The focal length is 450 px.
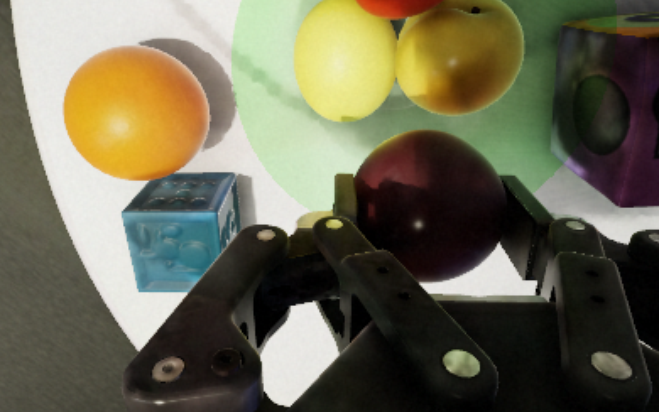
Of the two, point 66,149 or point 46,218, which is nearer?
point 66,149

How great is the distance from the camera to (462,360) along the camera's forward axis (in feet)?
0.249

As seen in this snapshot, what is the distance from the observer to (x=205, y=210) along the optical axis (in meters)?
0.247

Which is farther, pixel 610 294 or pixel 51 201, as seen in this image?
pixel 51 201

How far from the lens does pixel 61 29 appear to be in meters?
0.253

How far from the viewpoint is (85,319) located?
1735 millimetres

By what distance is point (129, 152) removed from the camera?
21.0 centimetres

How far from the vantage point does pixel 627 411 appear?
7.2 centimetres

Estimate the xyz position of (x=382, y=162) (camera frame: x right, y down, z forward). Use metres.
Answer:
(0.017, -0.014, 0.148)

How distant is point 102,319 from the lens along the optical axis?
5.688 ft

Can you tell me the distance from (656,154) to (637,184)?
0.015 metres

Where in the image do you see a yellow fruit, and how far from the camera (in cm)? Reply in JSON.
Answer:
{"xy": [445, 41], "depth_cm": 19.4}

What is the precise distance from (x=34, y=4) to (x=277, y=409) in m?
0.272

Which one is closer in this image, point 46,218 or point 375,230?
point 375,230

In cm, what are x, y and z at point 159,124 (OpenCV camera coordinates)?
(-8.0, -3.9, 21.0)

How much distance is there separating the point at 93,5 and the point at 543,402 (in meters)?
0.279

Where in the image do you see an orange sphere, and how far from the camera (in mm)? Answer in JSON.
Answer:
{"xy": [141, 93], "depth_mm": 205}

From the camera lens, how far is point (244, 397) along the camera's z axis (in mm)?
78

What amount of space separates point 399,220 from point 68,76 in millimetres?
232

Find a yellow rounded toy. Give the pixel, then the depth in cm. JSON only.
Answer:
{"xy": [355, 78], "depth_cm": 20.7}
